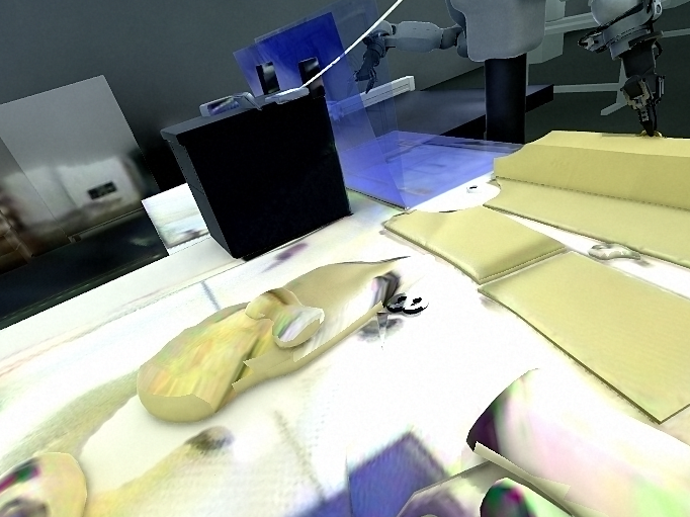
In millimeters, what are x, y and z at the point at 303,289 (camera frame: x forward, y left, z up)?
(784, 91, -67)

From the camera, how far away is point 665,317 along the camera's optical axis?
0.57 m

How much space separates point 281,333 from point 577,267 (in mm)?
521

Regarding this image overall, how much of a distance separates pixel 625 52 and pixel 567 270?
51.9 centimetres

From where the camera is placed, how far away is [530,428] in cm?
39.9

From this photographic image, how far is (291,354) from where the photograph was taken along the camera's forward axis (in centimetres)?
62.9

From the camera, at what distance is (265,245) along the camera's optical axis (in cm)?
108.0

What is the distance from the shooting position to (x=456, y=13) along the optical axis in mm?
1547

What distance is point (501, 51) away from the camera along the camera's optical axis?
1.32m

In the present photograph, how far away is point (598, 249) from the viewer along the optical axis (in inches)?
28.91

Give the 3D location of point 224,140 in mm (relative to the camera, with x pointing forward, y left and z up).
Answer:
(935, 298, 282)

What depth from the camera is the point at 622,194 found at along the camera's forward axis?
2.865 feet

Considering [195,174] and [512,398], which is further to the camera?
[195,174]

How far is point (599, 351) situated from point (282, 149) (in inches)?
31.09

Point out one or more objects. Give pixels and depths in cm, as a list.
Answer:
- black box (243, 146): 95.8 cm

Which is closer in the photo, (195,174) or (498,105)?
(195,174)

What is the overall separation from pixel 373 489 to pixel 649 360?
1.255 ft

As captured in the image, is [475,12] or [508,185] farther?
[475,12]
